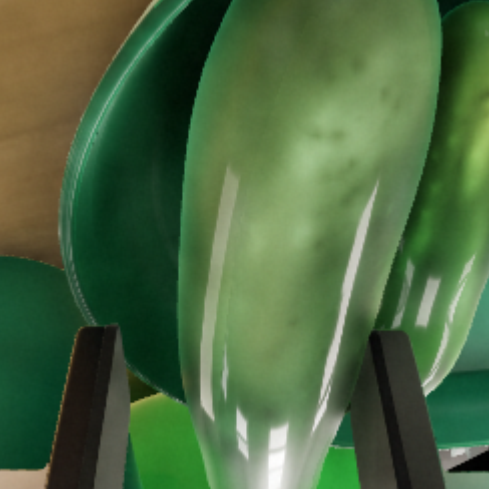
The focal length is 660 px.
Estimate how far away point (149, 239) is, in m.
0.13
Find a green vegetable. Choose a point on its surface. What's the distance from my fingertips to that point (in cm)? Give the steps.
Where the fingertips would meet: pixel (241, 362), depth ≈ 11.2 cm
Green vegetable: pixel (331, 83), depth ≈ 6.5 cm
Forward = object depth - fingertip depth = 6.5 - 11.2 = -4.7 cm
Right of the fingertips ≈ 0.8 cm
Down from the fingertips ≈ -3.4 cm
Distance = √(forward² + right² + down²) = √((-4.7)² + 0.8² + (-3.4)²) = 5.9 cm
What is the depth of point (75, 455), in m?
0.08
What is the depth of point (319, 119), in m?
0.07
